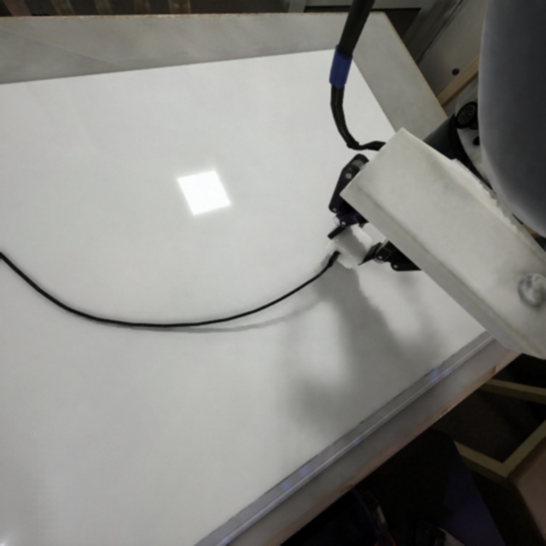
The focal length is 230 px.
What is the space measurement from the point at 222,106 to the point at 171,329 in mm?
345

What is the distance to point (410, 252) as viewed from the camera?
124 millimetres

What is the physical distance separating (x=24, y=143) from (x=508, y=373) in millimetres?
2057

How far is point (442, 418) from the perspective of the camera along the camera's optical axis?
45.16 inches

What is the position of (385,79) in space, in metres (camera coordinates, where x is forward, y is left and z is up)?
(0.477, -0.232, 0.400)

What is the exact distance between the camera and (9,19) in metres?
0.323

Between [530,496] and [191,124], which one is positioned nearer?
[191,124]

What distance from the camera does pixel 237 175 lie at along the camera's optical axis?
34.1 centimetres

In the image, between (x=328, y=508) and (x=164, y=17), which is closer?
(x=328, y=508)

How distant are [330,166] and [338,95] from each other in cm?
25.0

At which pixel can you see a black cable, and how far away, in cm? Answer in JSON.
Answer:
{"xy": [260, 308], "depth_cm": 27.4}

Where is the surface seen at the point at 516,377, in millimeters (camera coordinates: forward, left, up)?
(1308, -1383, -593)

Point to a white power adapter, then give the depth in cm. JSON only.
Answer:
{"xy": [352, 236], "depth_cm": 28.8}

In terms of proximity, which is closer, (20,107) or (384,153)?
(384,153)

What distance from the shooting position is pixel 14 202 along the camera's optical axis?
0.875 feet

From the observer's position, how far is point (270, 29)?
436mm

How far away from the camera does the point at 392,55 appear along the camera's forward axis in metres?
0.503

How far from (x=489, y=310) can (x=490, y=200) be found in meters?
0.055

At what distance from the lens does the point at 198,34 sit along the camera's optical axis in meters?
0.393
